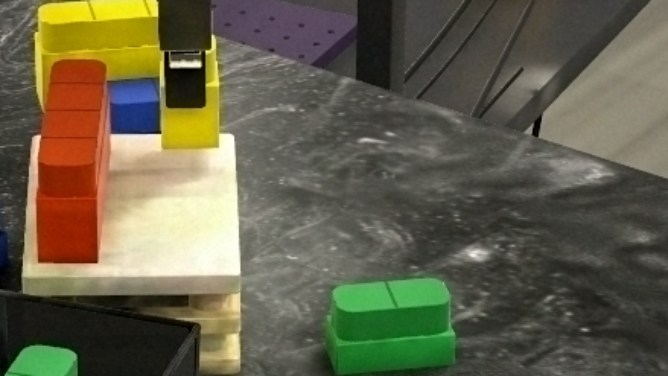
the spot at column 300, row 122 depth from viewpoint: 1.86 meters
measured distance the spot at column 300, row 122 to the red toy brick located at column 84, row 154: 0.31 meters
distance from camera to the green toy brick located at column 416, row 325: 1.60 meters
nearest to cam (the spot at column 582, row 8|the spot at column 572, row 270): the spot at column 572, row 270
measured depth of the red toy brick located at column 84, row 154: 1.56 meters
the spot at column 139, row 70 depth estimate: 1.78 meters
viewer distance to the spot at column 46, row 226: 1.57 meters
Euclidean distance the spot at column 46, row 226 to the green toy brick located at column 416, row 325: 0.20 meters
